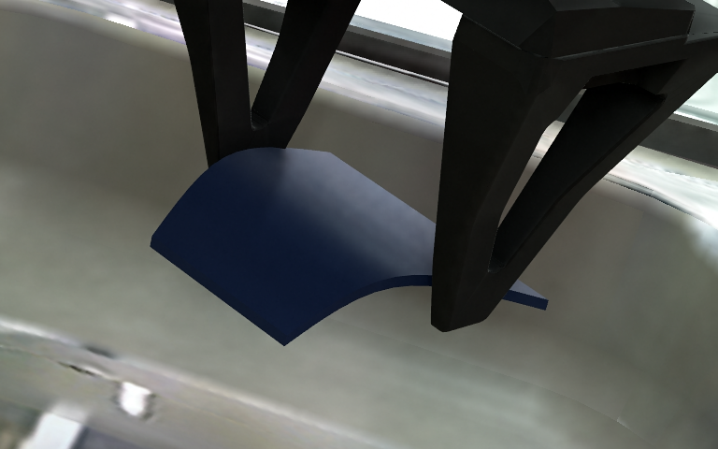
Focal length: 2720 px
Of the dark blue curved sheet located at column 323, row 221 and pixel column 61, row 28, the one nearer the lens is the dark blue curved sheet located at column 323, row 221.
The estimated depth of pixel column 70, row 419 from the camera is 66.9 centimetres.
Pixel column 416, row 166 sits 73.2 centimetres from the camera.
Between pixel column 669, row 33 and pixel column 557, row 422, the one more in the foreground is pixel column 669, row 33.
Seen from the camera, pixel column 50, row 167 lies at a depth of 74.9 centimetres.
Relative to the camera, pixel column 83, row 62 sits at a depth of 74.1 centimetres.
